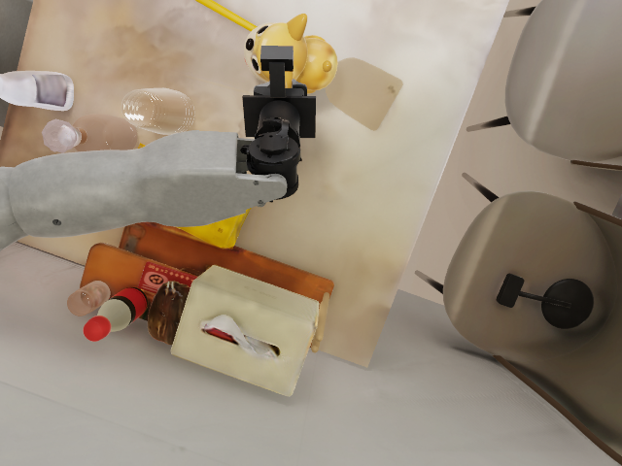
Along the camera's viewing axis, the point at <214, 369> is 0.848 meters out.
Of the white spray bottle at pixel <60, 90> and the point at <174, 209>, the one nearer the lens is the point at <174, 209>.
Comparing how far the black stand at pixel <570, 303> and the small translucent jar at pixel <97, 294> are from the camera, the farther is the black stand.
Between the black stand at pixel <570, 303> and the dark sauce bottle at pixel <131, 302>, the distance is 0.993 meters.
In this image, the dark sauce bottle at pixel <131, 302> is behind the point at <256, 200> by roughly 0.196 meters.
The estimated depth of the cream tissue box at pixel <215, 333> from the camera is 0.841 meters.
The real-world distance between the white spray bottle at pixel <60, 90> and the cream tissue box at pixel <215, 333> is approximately 0.516 meters.
